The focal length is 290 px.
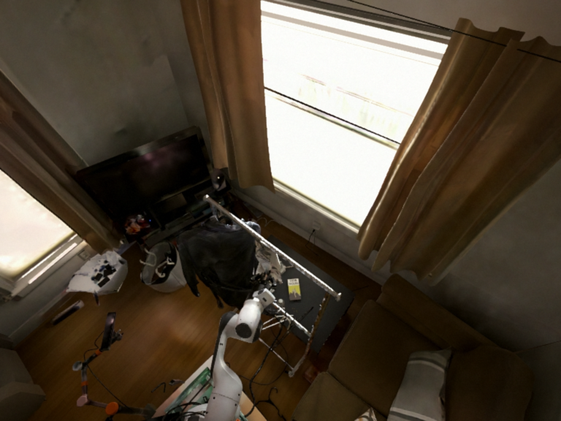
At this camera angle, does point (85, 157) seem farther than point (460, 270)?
Yes

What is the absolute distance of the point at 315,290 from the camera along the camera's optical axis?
2.388m

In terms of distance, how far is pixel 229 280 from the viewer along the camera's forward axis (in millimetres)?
1847

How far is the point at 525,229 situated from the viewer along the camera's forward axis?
1.559 meters

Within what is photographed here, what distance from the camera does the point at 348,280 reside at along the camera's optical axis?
291.3cm

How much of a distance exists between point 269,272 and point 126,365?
193.7cm

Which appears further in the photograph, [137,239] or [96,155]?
[137,239]

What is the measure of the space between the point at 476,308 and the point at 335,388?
1.254 metres

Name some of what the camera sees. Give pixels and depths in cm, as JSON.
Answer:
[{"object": "clothes rack", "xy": [326, 299], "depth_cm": 121.7}, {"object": "striped grey pillow", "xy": [421, 379], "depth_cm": 188.9}, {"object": "round basket", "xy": [166, 282], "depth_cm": 262.3}, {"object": "book", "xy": [295, 289], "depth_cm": 237.6}]

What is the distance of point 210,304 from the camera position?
9.118 feet

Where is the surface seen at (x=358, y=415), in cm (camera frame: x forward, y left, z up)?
(190.2, -50.7, -133.5)

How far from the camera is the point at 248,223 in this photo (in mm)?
1551

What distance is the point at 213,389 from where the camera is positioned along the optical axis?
3.529ft

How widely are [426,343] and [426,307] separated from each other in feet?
1.104

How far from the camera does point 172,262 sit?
2606mm

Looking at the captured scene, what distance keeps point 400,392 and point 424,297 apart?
0.645 meters

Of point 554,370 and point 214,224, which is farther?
point 554,370

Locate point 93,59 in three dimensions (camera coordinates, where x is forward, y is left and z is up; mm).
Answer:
(2009, 1285, 1038)
